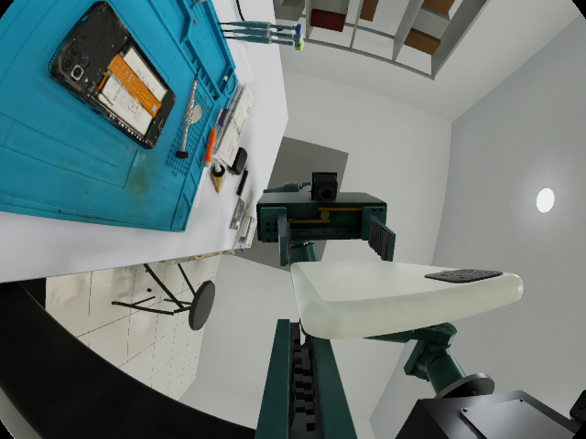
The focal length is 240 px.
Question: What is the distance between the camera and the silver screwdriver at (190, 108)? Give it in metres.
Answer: That's 0.29 m.

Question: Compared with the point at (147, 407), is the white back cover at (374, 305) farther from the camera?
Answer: no

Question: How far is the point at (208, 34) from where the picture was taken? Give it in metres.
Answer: Around 0.26 m.

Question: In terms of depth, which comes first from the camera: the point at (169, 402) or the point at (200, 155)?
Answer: The point at (169, 402) is nearer the lens.

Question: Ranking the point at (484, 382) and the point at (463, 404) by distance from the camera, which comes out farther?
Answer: I'd go with the point at (484, 382).

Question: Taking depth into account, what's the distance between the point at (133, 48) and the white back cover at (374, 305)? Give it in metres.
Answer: My estimate is 0.26 m.

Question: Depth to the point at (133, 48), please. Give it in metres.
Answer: About 0.15 m from the camera.

